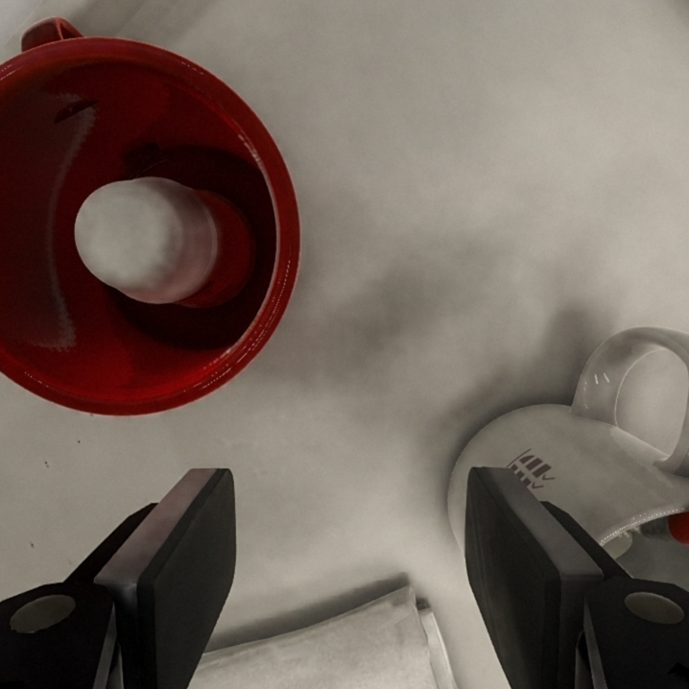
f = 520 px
Looking at this photo, what's the depth of the small white container located at (205,243)? Roughly is fine. 0.15 metres
delta depth point (73,320) vs point (516,502)? Roughly is fine. 0.10 metres
Which has the larger distance to the camera, point (463,137) or point (90,72)? Point (463,137)
How far does point (185,5) lie from the point of view of this shot? Roughly is fine. 0.20 metres
What distance is there between the small white container located at (205,243) and point (650,6)? Roughly is fine. 0.19 metres
camera to point (650,6) distance pls
Roughly is fine. 0.20 metres
Tell me how far into the scene point (156,20) sits, measured from the camera. Roughly is fine. 0.20 metres
